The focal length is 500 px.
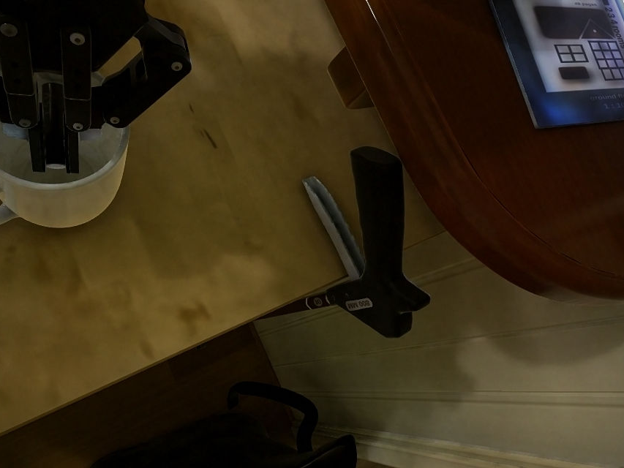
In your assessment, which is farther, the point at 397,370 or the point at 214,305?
the point at 397,370

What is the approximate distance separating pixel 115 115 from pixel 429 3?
0.709 feet

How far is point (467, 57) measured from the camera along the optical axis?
1.100 ft

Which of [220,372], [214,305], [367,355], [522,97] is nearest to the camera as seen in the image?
[522,97]

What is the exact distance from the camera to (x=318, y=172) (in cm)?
45.3

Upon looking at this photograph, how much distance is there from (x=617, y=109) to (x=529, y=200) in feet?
0.44

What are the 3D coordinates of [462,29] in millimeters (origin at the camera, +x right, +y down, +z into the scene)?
(103, -140, 341)

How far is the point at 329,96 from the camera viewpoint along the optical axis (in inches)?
18.97

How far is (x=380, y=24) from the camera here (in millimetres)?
319

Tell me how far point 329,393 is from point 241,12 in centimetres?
80.3

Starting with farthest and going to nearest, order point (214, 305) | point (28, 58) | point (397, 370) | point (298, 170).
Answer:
1. point (397, 370)
2. point (298, 170)
3. point (214, 305)
4. point (28, 58)

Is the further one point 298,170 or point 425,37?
point 298,170

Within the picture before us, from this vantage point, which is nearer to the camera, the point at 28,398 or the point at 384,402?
the point at 28,398

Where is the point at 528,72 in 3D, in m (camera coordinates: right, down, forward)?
(0.152, -0.113, 0.351)

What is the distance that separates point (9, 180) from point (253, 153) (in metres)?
0.21

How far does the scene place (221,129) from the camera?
42.8cm

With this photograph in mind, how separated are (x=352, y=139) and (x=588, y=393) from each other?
0.35m

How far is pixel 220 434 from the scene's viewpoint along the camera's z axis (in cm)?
108.6

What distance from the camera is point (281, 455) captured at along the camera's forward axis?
0.97 meters

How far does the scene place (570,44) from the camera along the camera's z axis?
379 mm

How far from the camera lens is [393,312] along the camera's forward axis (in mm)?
387

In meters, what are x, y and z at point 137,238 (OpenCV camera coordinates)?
(-0.130, 0.003, 0.376)

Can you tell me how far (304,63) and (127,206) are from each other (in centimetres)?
21.9
